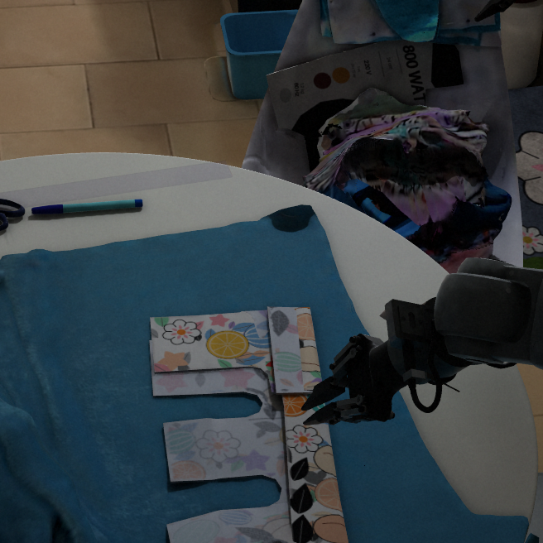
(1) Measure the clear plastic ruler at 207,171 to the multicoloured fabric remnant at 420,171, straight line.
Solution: 1.5 ft
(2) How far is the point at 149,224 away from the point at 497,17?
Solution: 2.5 ft
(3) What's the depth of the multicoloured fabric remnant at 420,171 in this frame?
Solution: 9.8 ft
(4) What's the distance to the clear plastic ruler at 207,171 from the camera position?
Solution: 8.7 ft
